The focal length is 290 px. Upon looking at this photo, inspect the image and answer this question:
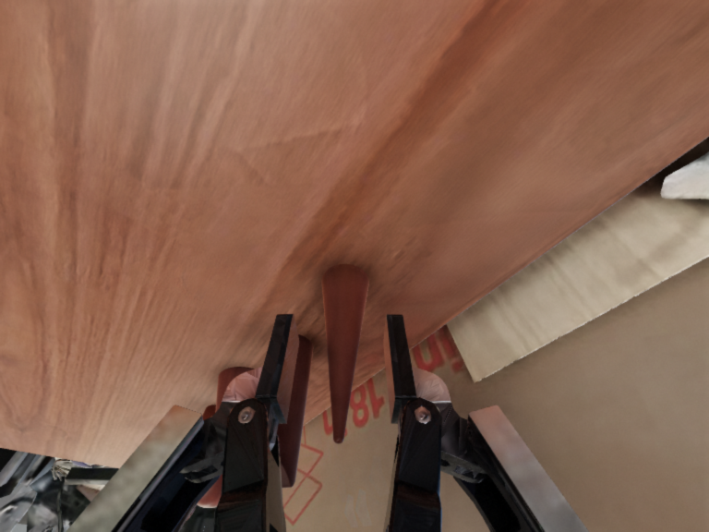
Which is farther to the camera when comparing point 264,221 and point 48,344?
point 48,344

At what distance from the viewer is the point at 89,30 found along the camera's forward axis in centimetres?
8.7

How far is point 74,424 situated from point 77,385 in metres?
0.083

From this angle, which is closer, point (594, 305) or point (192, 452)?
point (192, 452)

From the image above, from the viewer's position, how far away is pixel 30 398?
0.766 feet

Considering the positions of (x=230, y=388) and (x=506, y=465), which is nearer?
(x=506, y=465)

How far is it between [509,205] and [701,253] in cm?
6.9

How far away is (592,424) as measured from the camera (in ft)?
0.400

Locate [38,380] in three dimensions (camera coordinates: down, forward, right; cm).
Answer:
(8.5, 21.5, -23.6)

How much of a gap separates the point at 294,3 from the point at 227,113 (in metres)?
0.039

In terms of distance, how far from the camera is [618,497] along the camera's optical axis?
0.110 metres

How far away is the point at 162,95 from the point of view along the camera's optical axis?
0.321 ft

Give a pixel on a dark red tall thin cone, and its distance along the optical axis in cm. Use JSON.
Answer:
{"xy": [346, 304], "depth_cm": 12.7}

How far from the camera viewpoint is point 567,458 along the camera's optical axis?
12.5cm

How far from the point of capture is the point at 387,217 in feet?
0.417

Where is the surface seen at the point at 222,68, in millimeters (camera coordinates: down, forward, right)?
(-64, 93, -43)

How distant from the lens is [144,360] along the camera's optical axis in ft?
0.651
